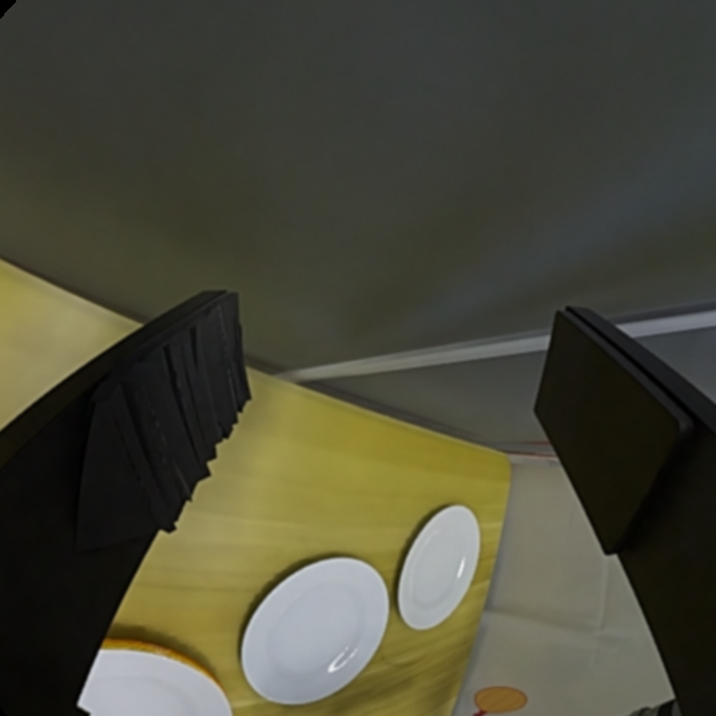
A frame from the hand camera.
straight-line distance the spot at (361, 585) to the white plate seen at (322, 651): 70mm
line length the spot at (366, 587) to the spot at (226, 349): 270mm
the white plate seen at (322, 651) z distance from camera: 232mm
line length the spot at (313, 667) to the spot at (172, 353): 306mm
spatial distance the spot at (361, 609) to the spot at (221, 422): 277mm
the spot at (226, 349) vs the spot at (366, 587) nearer: the spot at (226, 349)
closer: the spot at (361, 609) or the spot at (221, 422): the spot at (221, 422)
